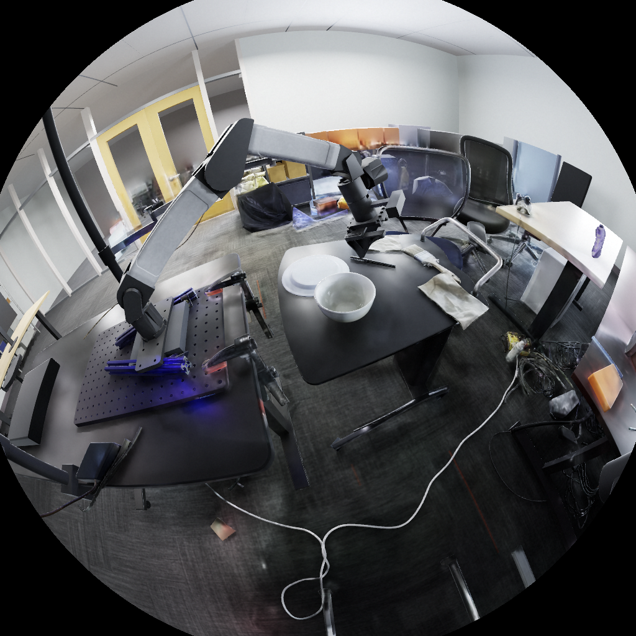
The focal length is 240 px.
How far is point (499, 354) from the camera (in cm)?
109.4
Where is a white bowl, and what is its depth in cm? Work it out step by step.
Location: (335, 298)
Opposite edges: (314, 297), (374, 297)
Span in the image = 374 - 314 = 60 px
Real span ≈ 12.7 cm
Depth = focal length * real span / span in the image = 240 * 12.7 / 60 = 50.8 cm
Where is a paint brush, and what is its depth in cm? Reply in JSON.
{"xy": [422, 259], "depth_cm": 62.3}
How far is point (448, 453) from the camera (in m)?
0.825
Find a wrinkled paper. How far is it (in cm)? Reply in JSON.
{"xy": [470, 312], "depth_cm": 45.6}
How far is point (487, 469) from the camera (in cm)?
71.6
